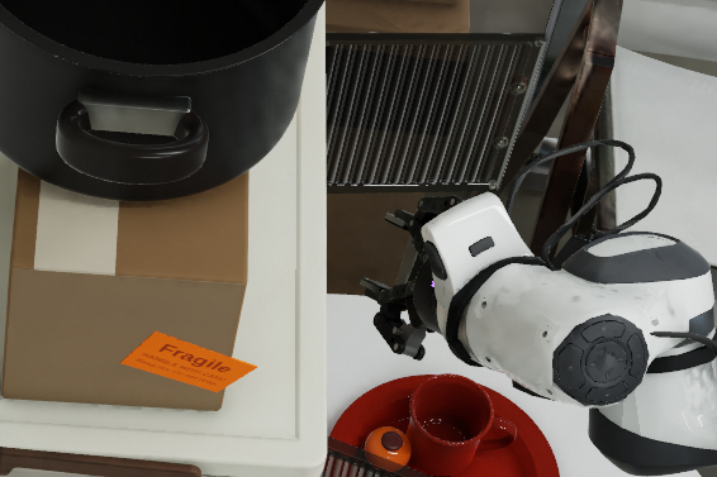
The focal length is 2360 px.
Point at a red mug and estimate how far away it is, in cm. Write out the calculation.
Pixel: (451, 399)
Edge pixels: (428, 378), (472, 460)
Size in pixels = sqrt((472 - 428)**2 + (460 - 378)**2) = 93 px
Real size ~ 10.3 cm
Distance from the camera = focal length * real size / size in pixels = 2360 * 10.3 / 93 = 261.4 cm
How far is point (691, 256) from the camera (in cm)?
174.9
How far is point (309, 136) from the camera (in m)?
1.77
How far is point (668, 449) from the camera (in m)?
1.76
